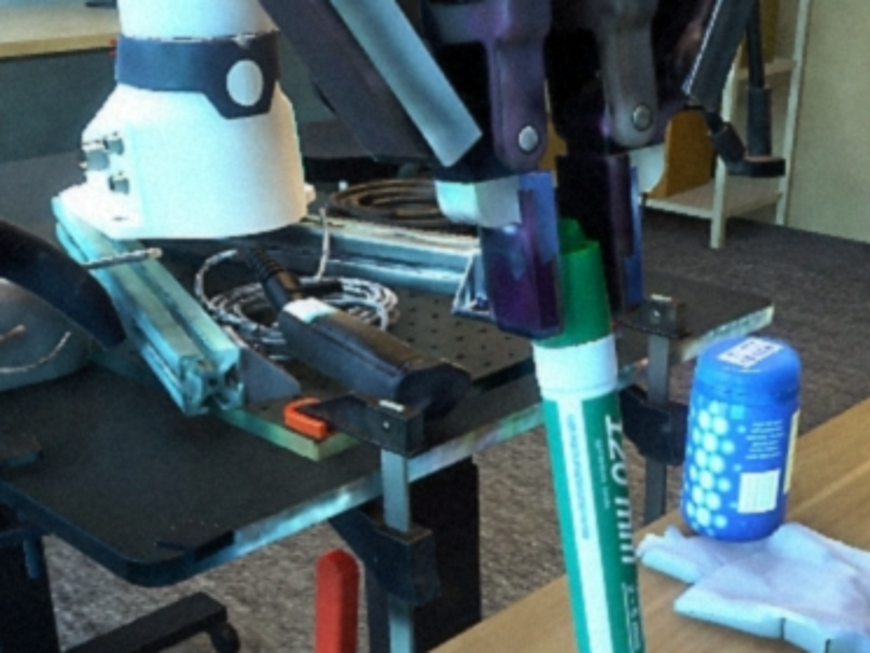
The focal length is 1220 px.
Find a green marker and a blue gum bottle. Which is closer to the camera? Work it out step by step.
Green marker: at (602, 490), depth ≈ 29.3 cm
Blue gum bottle: at (721, 471), depth ≈ 63.2 cm
Comparison: 29.3 < 63.2
Answer: green marker
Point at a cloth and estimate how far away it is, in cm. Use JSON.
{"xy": [815, 593], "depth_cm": 58.8}
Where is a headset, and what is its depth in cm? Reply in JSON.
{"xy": [5, 340], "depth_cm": 80.9}
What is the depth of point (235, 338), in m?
0.773
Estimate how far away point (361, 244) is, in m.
0.995
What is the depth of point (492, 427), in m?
0.783
